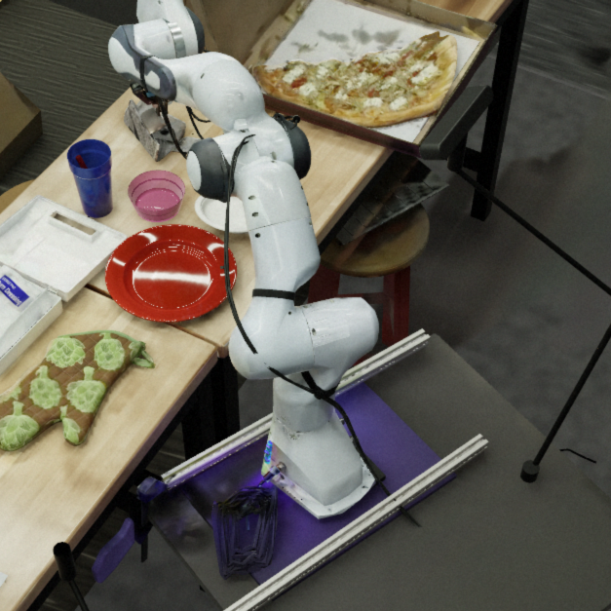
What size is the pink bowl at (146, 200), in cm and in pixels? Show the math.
Physical size ≈ 11.4 cm
Edge pixels: (128, 195), (183, 195)
Size in pixels = 183 − 128 = 55 px
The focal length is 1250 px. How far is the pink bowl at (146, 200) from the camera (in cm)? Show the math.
Depth = focal length × physical size / size in pixels = 1250 × 11.4 / 55 = 259.1 cm
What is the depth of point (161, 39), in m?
2.341
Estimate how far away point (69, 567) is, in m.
1.844
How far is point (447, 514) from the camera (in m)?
2.324
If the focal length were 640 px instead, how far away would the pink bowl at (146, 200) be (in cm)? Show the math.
Depth = focal length × physical size / size in pixels = 640 × 11.4 / 55 = 132.7 cm
